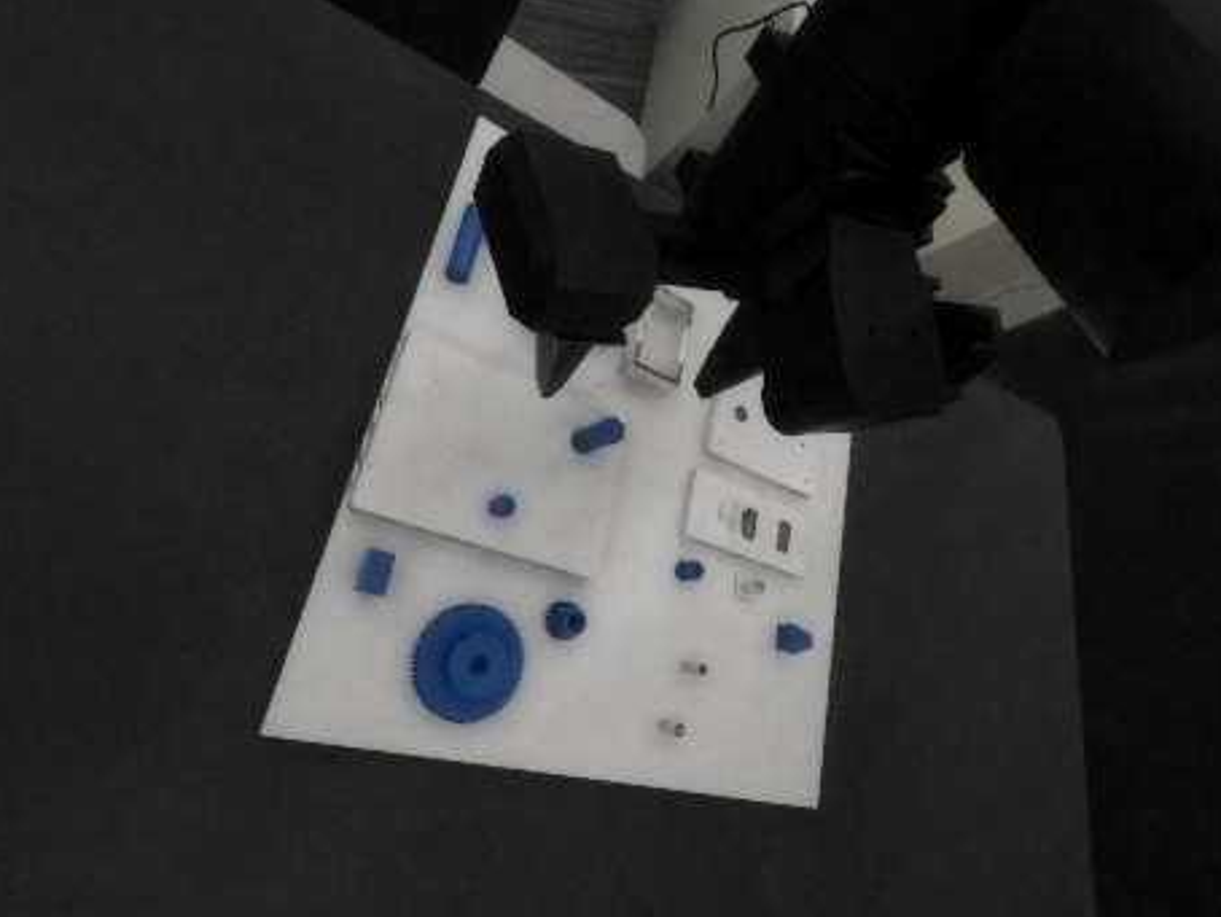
### How much jaw opening does the large blue gear near (450, 657) require?
2.4 inches

### what is distance of the large blue gear near (450, 657) to the camera
12.3 inches

